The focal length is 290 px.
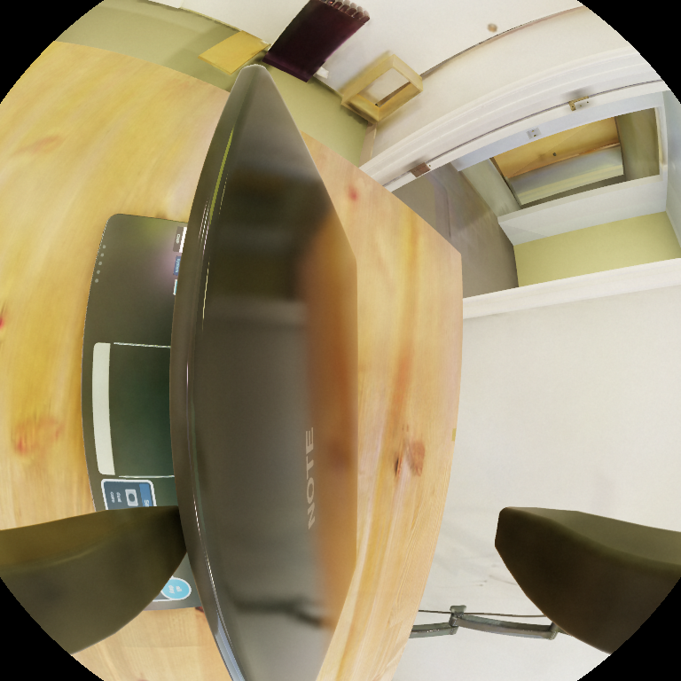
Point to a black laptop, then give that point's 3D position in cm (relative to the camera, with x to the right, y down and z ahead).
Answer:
(165, 359), at (-11.1, 1.2, 15.8)

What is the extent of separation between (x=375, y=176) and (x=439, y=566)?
5.420 feet

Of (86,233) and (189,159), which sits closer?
(86,233)

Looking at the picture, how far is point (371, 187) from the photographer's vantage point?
1.085 ft

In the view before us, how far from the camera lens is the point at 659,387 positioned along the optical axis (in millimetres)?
307

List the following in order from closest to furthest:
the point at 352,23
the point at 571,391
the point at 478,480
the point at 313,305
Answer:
the point at 313,305 → the point at 571,391 → the point at 478,480 → the point at 352,23

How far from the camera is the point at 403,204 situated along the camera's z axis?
1.216 feet

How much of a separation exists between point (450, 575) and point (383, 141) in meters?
1.93

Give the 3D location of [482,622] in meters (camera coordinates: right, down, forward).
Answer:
(0.293, 0.581, 0.326)

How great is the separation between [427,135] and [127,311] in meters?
1.35

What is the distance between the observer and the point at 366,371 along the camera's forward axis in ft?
0.95

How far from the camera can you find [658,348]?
32.2 cm

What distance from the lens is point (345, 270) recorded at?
0.623 ft

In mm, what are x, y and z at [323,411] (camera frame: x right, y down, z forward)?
(-8, 32, 127)

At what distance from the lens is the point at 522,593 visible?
1.237 ft

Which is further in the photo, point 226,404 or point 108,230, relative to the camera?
point 108,230

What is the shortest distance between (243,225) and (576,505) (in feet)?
2.35

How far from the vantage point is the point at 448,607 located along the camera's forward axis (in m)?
0.49
